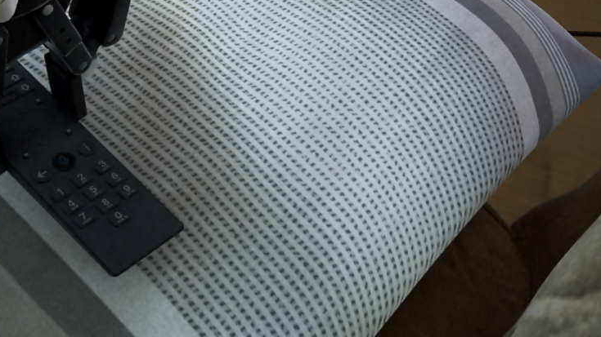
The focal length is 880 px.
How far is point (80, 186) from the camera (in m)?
0.424
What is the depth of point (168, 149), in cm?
49.5
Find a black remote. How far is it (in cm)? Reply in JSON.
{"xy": [97, 198], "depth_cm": 42.3}
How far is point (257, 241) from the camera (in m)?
0.474
